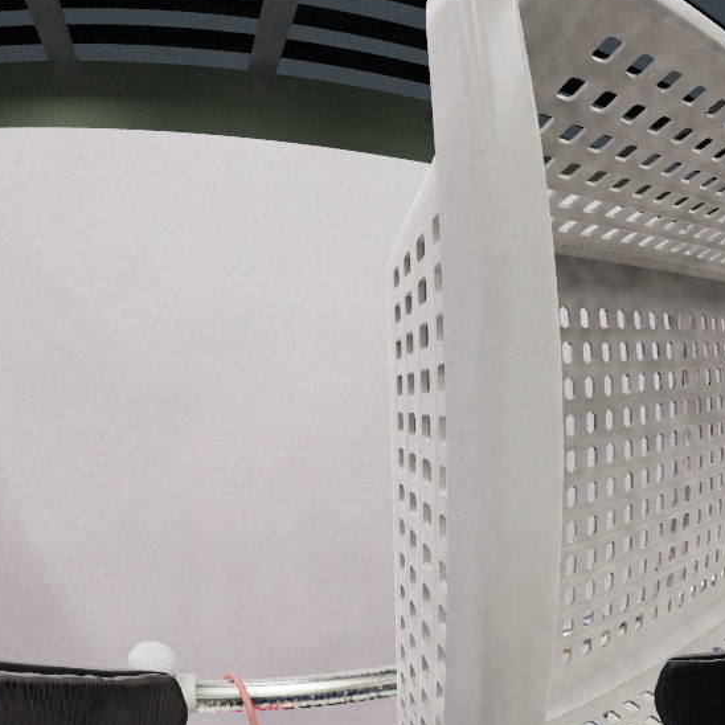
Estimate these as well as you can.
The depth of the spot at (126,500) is 53.4 centimetres.
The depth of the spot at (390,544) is 63.2 centimetres.
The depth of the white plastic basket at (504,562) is 5.2 centimetres.
